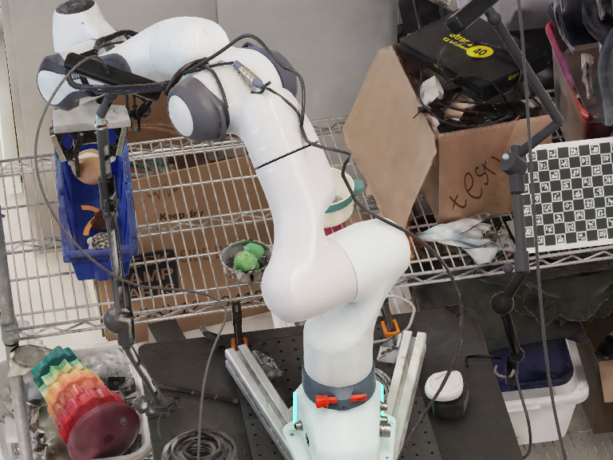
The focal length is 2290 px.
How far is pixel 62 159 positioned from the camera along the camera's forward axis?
4126 mm

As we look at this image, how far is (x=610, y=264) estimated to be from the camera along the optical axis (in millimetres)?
4486

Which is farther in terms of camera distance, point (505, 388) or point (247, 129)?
point (505, 388)

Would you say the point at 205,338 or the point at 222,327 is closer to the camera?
the point at 222,327

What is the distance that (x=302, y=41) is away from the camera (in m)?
5.267

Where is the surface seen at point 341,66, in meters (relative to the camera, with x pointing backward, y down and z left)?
(-5.326, -0.380, -0.081)

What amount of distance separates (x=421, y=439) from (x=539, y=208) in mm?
651

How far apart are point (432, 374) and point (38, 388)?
1.231m

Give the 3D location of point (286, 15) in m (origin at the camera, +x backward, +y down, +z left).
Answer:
(-5.218, -0.488, 0.045)

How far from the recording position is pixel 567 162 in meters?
4.267

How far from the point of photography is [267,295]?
138.19 inches

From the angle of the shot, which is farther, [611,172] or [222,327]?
[611,172]

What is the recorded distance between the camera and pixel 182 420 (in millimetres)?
3879

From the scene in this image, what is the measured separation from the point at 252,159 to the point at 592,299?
1242 mm

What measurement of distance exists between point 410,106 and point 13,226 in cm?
155.4

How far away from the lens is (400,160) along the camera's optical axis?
4.388m

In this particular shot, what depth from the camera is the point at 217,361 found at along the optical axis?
3998mm
